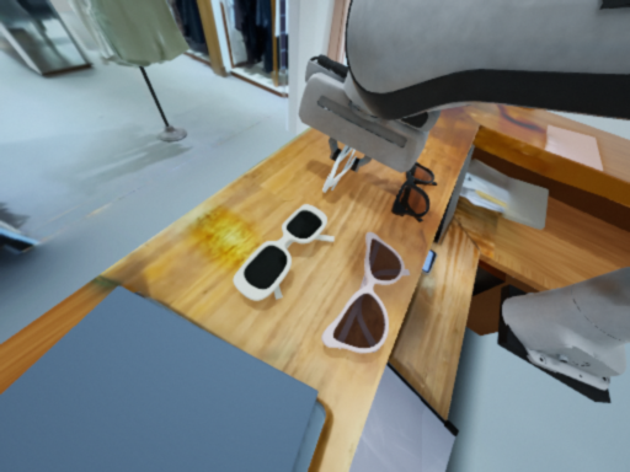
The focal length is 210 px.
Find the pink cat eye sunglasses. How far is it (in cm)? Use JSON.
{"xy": [364, 332], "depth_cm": 21.9}
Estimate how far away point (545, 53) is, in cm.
8.3
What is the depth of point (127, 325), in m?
0.20
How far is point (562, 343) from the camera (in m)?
0.41
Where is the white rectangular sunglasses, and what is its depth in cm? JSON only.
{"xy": [330, 183], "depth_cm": 33.3}
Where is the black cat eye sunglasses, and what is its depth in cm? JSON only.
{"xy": [407, 196], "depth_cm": 34.7}
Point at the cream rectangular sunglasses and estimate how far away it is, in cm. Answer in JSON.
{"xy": [297, 226], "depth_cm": 28.4}
